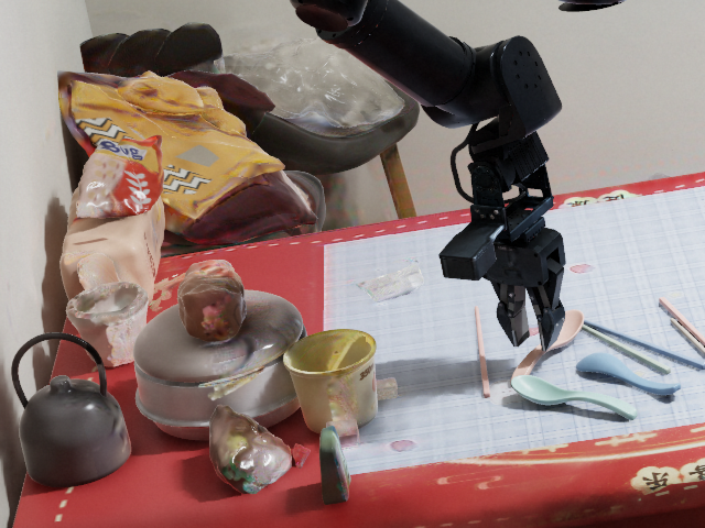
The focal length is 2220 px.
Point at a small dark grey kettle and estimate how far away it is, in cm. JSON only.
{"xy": [62, 438], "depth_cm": 241.1}
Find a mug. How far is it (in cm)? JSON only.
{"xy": [333, 378], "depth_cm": 240.1}
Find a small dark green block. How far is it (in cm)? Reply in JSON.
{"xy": [333, 458], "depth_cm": 228.1}
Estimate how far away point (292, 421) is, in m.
2.48
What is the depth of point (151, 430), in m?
2.52
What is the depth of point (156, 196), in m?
2.92
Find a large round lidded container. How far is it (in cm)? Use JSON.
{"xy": [167, 352], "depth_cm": 246.1}
